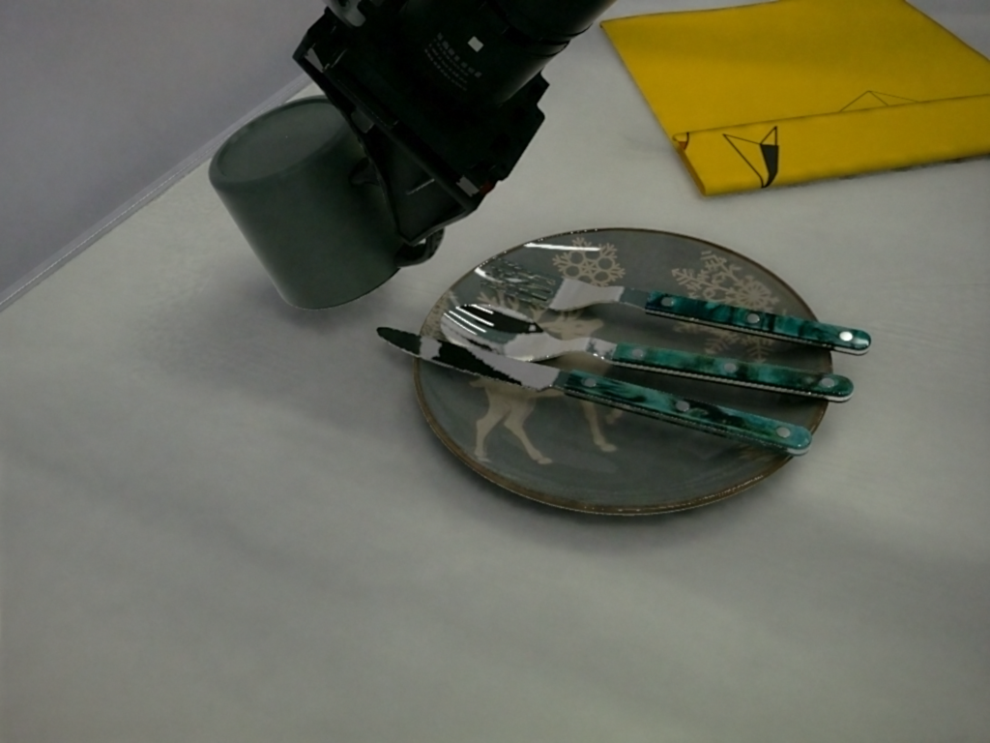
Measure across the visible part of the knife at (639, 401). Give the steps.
Physical size ≈ 22.5 cm
Edges: (381, 338), (810, 444)
Size in pixels = √((810 - 381)² + (444 - 338)²) = 442 px
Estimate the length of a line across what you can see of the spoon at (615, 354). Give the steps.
Physical size ≈ 21.6 cm
Edges: (440, 319), (846, 401)
Size in pixels = √((846 - 440)² + (401 - 319)²) = 414 px
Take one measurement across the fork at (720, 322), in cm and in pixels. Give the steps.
Physical size ≈ 21.3 cm
Edges: (486, 275), (868, 352)
Size in pixels = √((868 - 486)² + (352 - 275)²) = 390 px
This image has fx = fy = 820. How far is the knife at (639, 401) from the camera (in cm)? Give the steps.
Distance = focal length · physical size / size in pixels = 820 · 22.5 / 442 = 41.7 cm
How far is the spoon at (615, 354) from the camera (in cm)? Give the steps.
Distance = focal length · physical size / size in pixels = 820 · 21.6 / 414 = 42.8 cm
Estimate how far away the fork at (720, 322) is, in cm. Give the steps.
Distance = focal length · physical size / size in pixels = 820 · 21.3 / 390 = 44.8 cm
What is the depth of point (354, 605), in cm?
35.8
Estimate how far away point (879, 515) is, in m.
0.369
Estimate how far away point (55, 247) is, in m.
0.605
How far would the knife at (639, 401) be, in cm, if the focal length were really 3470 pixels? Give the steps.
Distance = focal length · physical size / size in pixels = 3470 · 22.5 / 442 = 176.6 cm
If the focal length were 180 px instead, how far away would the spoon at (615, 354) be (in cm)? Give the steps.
Distance = focal length · physical size / size in pixels = 180 · 21.6 / 414 = 9.4 cm
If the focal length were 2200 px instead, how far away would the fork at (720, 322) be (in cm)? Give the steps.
Distance = focal length · physical size / size in pixels = 2200 · 21.3 / 390 = 120.2 cm
